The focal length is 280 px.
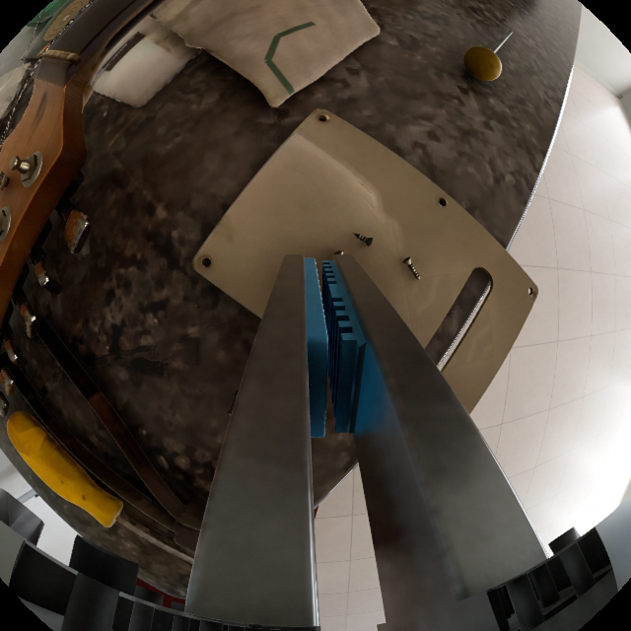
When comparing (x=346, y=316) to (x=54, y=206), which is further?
(x=54, y=206)

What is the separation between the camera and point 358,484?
0.92m

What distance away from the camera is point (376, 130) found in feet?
0.35

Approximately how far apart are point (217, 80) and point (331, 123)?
0.07 m

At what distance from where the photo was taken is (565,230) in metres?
0.91

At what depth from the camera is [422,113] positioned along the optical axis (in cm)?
10.7

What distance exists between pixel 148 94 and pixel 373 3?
6.04 inches

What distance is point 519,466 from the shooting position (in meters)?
0.96

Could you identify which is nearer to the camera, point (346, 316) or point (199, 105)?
point (346, 316)

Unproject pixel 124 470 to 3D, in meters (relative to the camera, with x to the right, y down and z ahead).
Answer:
(-0.101, 0.082, 0.110)

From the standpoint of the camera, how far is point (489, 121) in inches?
4.27

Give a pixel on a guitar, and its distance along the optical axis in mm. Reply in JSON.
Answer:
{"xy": [43, 184], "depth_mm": 58}

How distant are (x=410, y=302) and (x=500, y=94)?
14.9 cm

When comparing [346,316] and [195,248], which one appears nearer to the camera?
[346,316]

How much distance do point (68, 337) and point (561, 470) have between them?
1961mm

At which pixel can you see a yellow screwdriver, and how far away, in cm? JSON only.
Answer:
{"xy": [487, 70], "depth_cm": 9.3}

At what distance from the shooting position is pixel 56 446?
0.10 metres

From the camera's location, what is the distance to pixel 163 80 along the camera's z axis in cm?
9.5

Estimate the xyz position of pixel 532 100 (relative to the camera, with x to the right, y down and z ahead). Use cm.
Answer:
(14.5, -14.4, 10.9)
